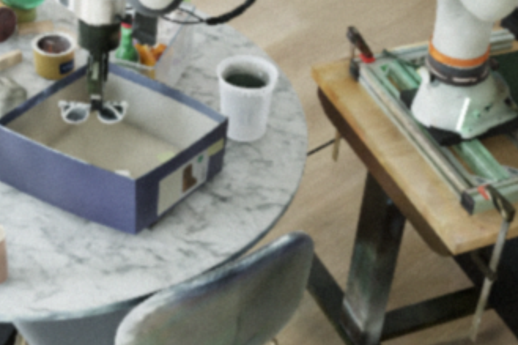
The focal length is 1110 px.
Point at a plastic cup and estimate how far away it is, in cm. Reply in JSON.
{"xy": [246, 115], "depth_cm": 212.4}
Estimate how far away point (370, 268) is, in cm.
246.1
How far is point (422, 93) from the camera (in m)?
2.241
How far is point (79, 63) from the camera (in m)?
2.302
